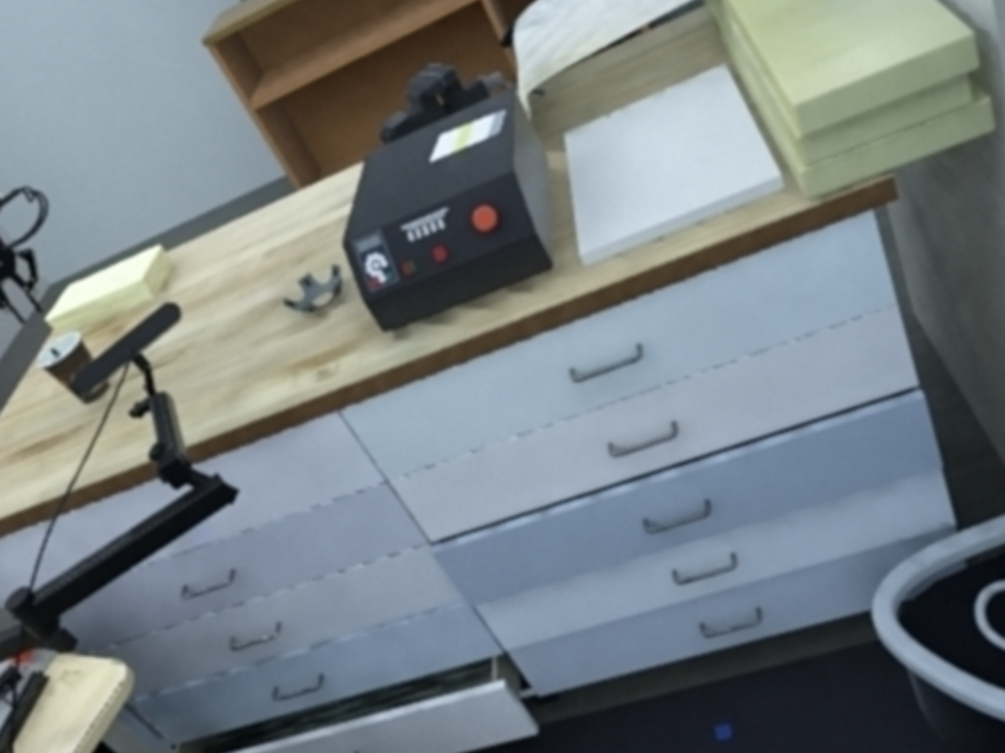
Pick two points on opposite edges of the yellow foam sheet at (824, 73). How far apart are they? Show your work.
True span ≈ 28.4 cm
Endpoints: (756, 108), (948, 12)
Apparent span = √((948 - 756)² + (108 - 12)²) = 215 px
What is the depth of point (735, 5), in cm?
144.3
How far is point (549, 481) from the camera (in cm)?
153.1
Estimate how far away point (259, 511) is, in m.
1.59
